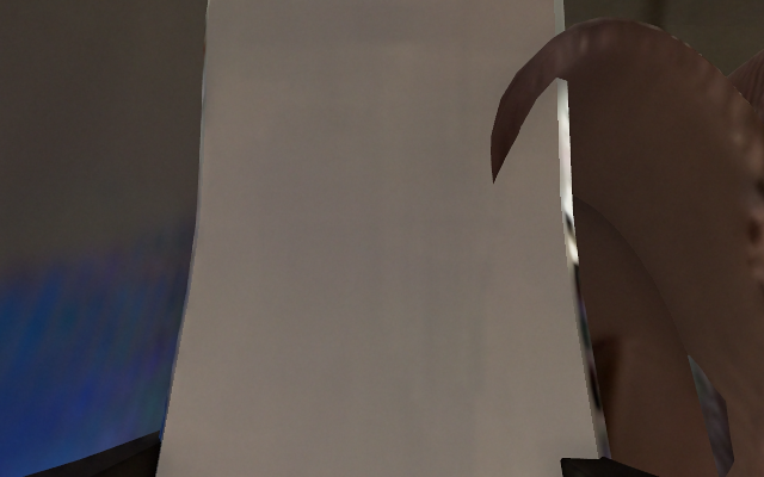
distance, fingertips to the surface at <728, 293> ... 0.086 meters
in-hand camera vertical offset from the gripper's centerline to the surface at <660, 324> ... up: 0.015 meters
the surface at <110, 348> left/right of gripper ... left
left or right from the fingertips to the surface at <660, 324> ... right
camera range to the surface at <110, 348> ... 0.115 meters
